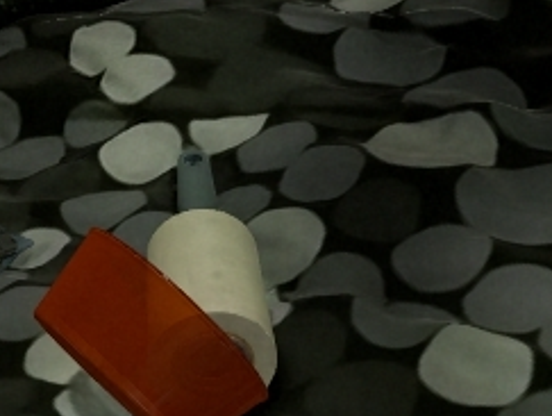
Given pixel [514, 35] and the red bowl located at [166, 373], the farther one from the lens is pixel [514, 35].
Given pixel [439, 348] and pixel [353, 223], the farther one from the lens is pixel [353, 223].
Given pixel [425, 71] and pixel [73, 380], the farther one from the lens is pixel [425, 71].
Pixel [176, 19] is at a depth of 29.1 inches.
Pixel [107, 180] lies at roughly 25.3 inches from the camera.
